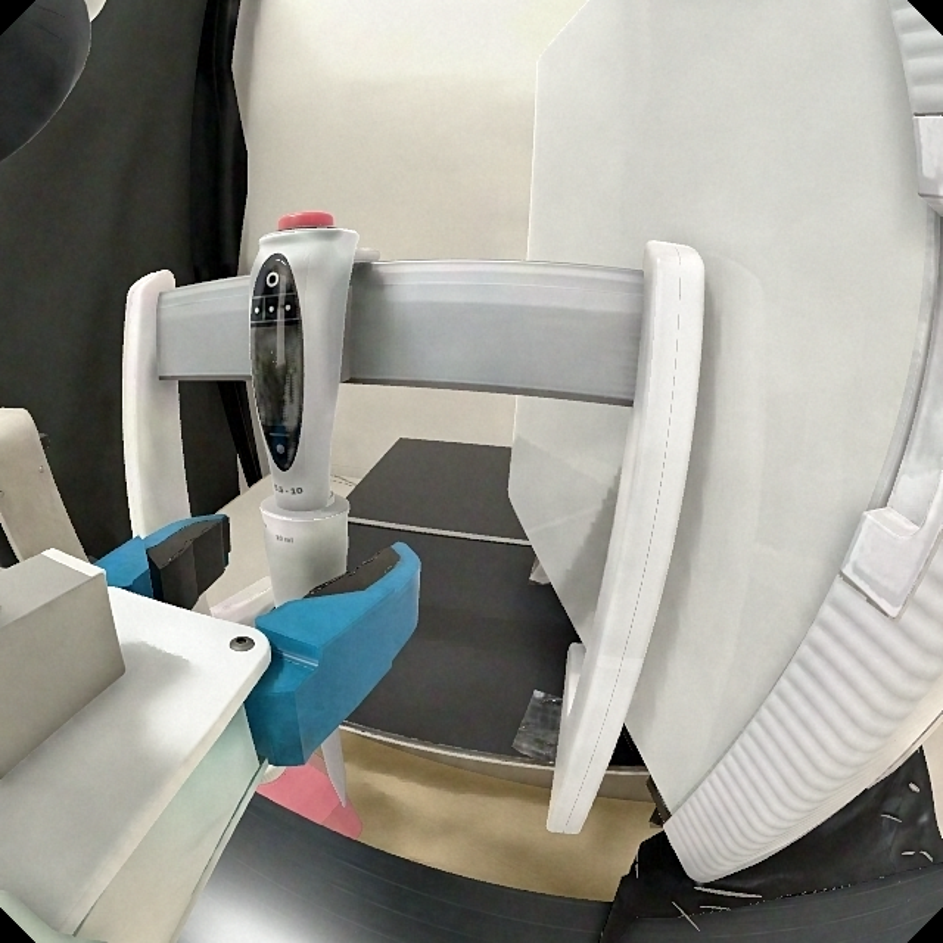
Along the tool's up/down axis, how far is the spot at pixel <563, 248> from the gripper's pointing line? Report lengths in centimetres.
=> Approximately 16.0 centimeters up.
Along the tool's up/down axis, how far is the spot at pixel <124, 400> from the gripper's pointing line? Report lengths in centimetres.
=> Approximately 7.5 centimeters up.
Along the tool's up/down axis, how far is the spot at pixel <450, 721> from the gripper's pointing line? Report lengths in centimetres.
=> Approximately 14.4 centimeters down.
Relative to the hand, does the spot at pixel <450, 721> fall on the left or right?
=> Right.
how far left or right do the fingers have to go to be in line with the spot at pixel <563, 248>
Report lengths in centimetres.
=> Around 12.1 centimeters right.
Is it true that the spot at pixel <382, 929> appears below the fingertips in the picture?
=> Yes.
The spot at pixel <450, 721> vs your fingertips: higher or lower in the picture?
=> The spot at pixel <450, 721> is lower in the picture.
